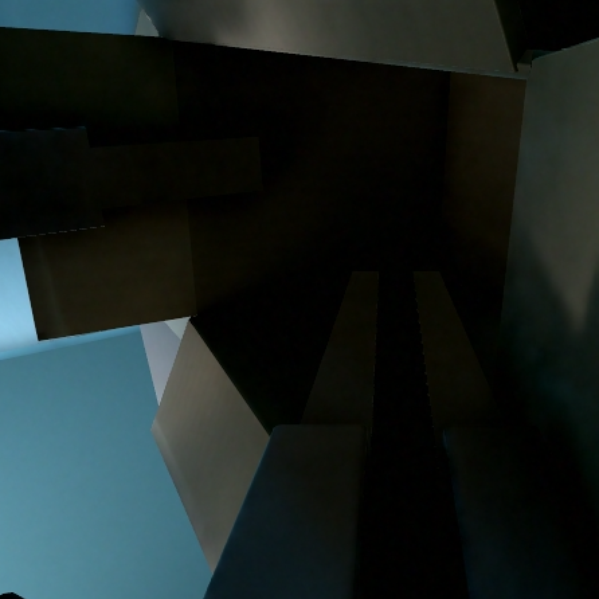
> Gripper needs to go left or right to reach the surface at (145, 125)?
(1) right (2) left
2
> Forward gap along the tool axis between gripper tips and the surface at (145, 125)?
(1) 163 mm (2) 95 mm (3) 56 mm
2
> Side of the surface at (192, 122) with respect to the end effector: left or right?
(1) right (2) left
2
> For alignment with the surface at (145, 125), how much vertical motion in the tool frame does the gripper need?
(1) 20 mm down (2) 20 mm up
2
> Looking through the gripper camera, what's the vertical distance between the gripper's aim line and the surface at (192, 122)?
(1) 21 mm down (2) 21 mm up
2
